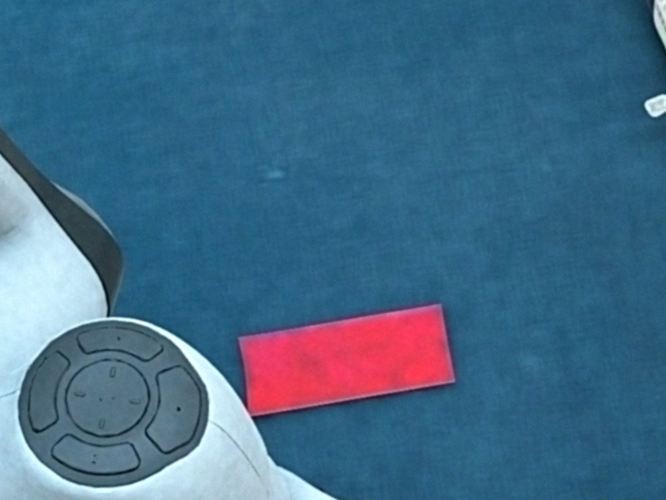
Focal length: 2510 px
> Along the viewing direction, how far away is the red paper strip at (351,363), in m?
That's 1.34 m.
> The spot at (88,230) closer than 2 m to the lens?
Yes
> Camera distance of the spot at (430,305), in m?
It's 1.35 m away.
> Estimate the distance that separates the red paper strip at (351,363) and the spot at (545,206). I need it in m.
~0.14 m
> I'd like to know which is nearer the camera: the spot at (39,394) or the spot at (191,311).
Looks like the spot at (39,394).
> What depth would a depth sensor at the camera report for the spot at (148,228), in m?
1.38 m.
